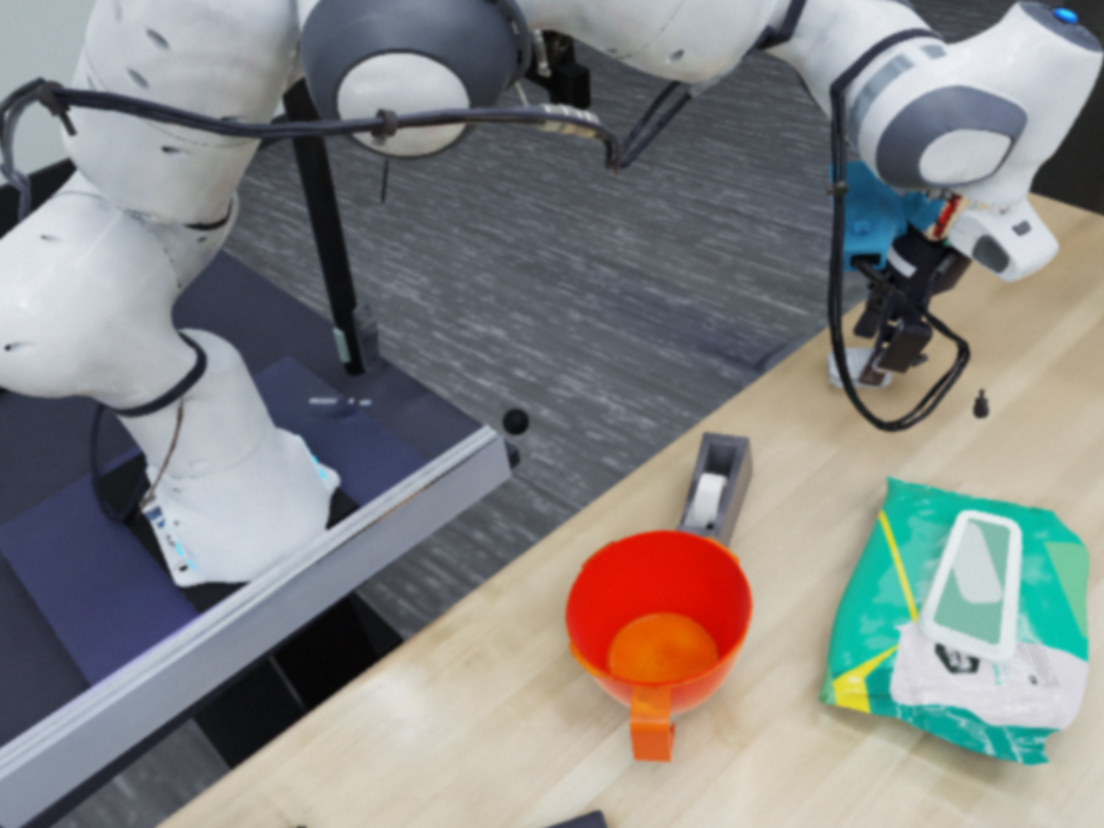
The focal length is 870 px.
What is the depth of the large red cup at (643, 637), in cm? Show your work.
Physical size: about 14.1 cm
Endpoints: (607, 692), (709, 538)
Size in pixels = sqrt((709 - 607)^2 + (692 - 538)^2) = 185 px
Depth = focal length * physical size / size in pixels = 870 * 14.1 / 185 = 66.3 cm
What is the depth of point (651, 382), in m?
2.44
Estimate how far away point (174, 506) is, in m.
0.80
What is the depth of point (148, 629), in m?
0.82
